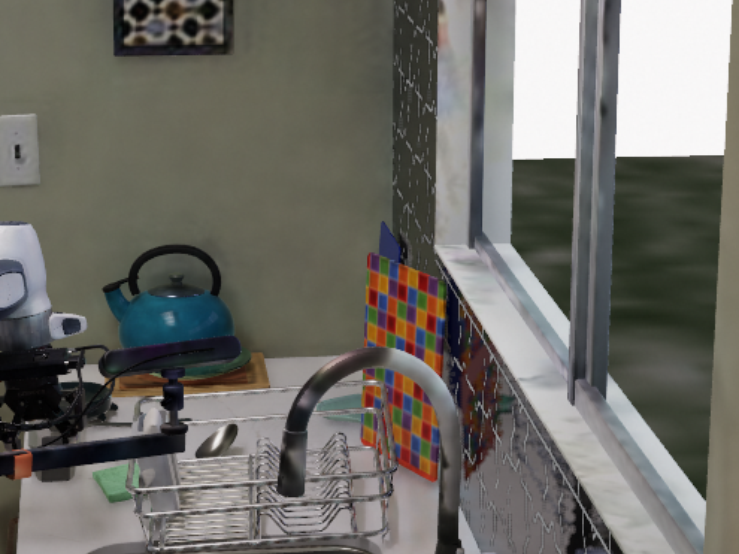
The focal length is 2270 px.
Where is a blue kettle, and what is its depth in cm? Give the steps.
Position in the image: (176, 305)
Opposite edges: (106, 301), (220, 287)
Apparent size = sqrt((220 - 106)^2 + (301 - 287)^2) = 115 px
True size: about 19.8 cm
Depth = focal length * true size / apparent size = 2270 * 19.8 / 115 = 390.8 cm
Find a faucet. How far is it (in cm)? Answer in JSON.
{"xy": [294, 466], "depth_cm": 282.8}
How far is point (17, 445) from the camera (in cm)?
320.8
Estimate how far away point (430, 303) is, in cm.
343.1
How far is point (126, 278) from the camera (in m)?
3.91
